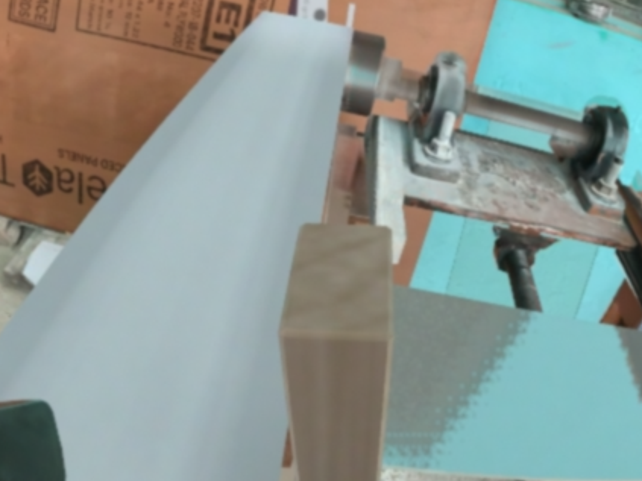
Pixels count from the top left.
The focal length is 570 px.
The camera sees the spot at (252, 458) at a depth of 168 millimeters.
The camera depth at the spot at (173, 166) is 286 millimeters.
Out of the spot at (531, 477) and the brown wooden stick seen at (325, 320), the one further from the camera is the spot at (531, 477).
The spot at (450, 22) appears at a camera distance of 1071 millimeters.
The spot at (114, 281) and the spot at (213, 20) differ in depth, and the closer of them is the spot at (114, 281).
Seen from the camera, the spot at (158, 242) lies at a depth of 236 millimeters.
